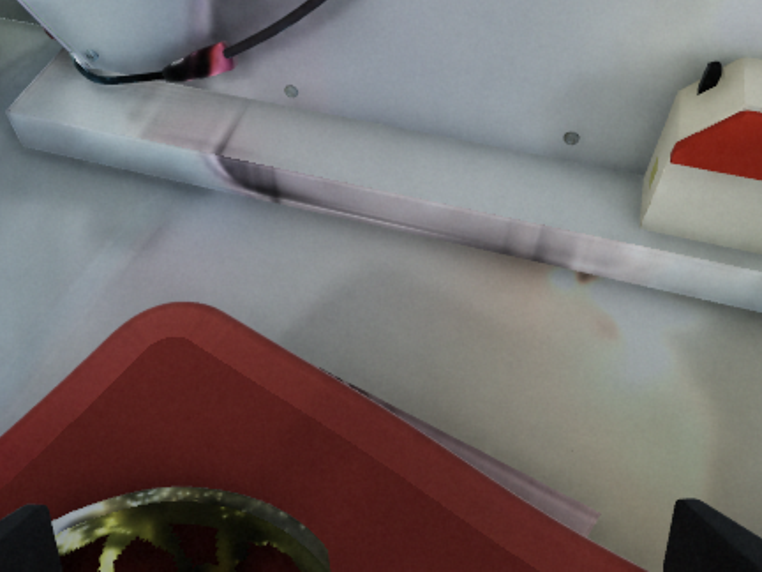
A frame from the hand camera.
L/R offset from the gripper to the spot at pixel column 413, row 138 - 2 centimetres to the right.
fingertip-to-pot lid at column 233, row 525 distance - 4 centimetres.
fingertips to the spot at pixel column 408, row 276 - 16 centimetres.
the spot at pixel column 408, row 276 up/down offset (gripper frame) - 3 centimetres down.
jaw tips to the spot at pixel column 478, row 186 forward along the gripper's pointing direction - 17 centimetres.
